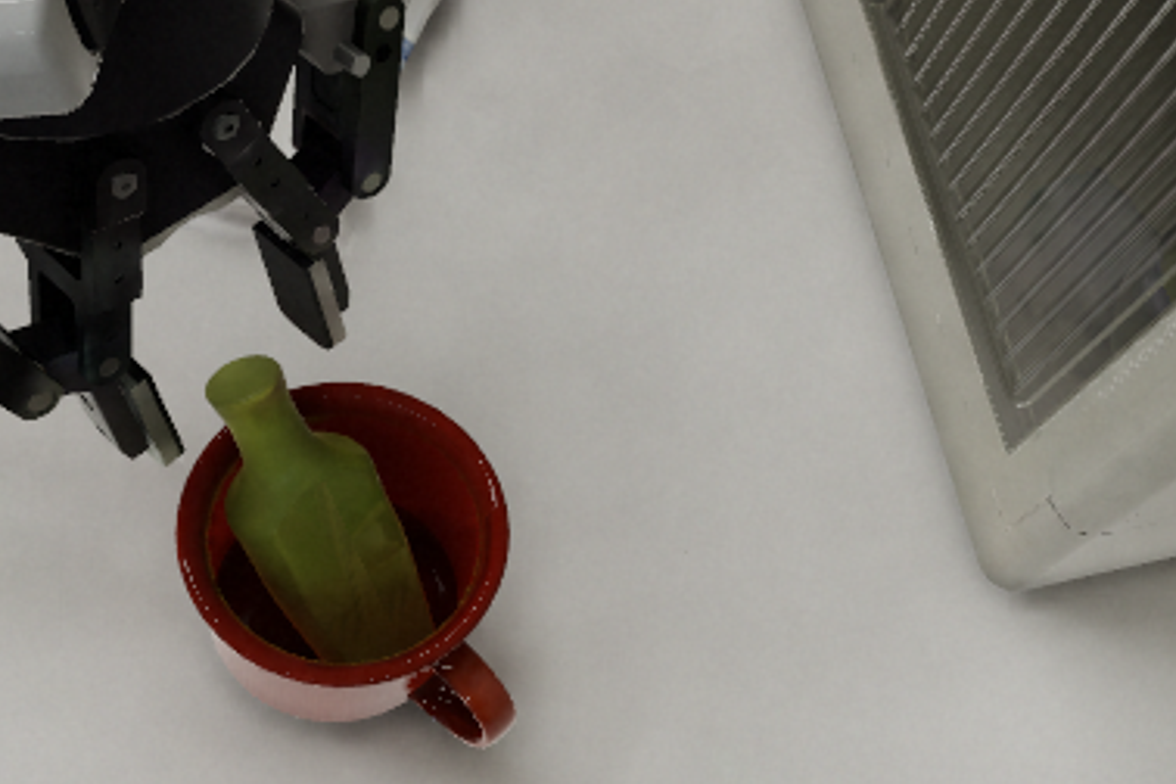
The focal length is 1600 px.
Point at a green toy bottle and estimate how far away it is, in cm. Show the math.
Pixel: (306, 499)
Edges: (241, 544), (377, 476)
Size in the image = √((377 − 241)² + (544 − 476)²) = 152 px
Real size ≈ 4.2 cm
Distance = focal length × real size / size in the image = 1600 × 4.2 / 152 = 44.2 cm
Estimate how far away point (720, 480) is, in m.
0.586
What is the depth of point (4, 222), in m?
0.328
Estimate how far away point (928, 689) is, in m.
0.581
